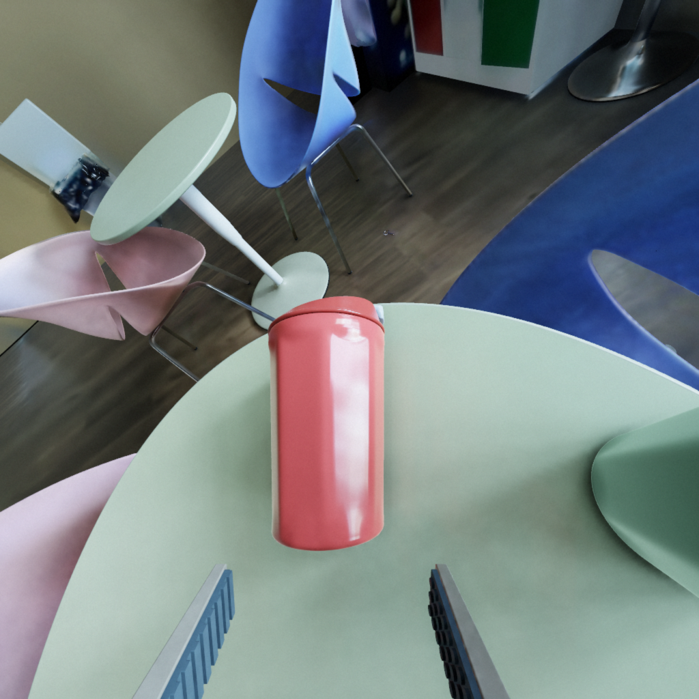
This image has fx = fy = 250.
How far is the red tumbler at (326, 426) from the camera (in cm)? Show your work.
True span ≈ 12.2 cm
Endpoints: (326, 312), (326, 550)
Apparent span = 550 - 312 = 238 px
Depth = focal length · true span / apparent span = 250 · 12.2 / 238 = 12.8 cm
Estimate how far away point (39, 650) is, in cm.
38.8
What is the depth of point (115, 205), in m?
0.77
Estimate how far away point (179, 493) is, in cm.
24.6
